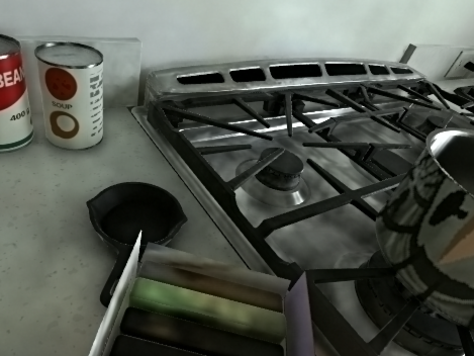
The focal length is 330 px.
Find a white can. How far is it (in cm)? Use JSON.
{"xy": [59, 84], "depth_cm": 36.7}
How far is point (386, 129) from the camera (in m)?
0.732
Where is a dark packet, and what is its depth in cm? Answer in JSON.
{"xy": [159, 327], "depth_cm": 15.6}
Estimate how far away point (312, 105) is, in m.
0.669
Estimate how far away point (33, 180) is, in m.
0.372
